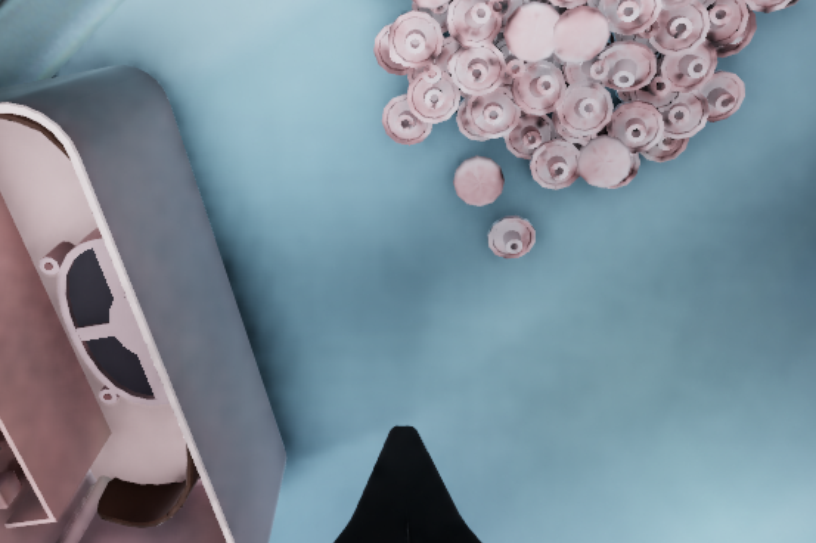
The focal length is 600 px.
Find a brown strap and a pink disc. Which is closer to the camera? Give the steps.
Brown strap: at (117, 493), depth ≈ 23.6 cm
Pink disc: at (520, 242), depth ≈ 19.4 cm
Compare the depths: 19.4 < 23.6
Answer: pink disc
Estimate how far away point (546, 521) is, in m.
0.25
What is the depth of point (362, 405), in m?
0.23
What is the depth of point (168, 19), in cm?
17.9
